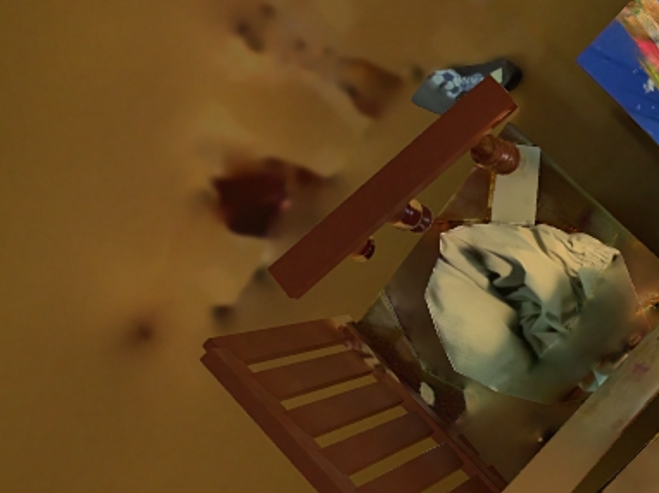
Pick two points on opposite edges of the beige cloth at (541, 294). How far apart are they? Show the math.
Actual size ≈ 35.4 cm
Edge pixels: (515, 396), (559, 229)
Size in pixels = sqrt((559 - 515)^2 + (396 - 229)^2) = 173 px
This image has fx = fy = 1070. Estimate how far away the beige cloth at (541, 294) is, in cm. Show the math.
Distance = focal length * actual size / size in pixels = 1070 * 35.4 / 173 = 218.9 cm
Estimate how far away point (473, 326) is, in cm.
216.3
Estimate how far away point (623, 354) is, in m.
2.166
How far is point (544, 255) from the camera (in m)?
2.177
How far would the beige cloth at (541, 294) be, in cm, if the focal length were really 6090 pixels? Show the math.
Distance = focal length * actual size / size in pixels = 6090 * 35.4 / 173 = 1246.2 cm
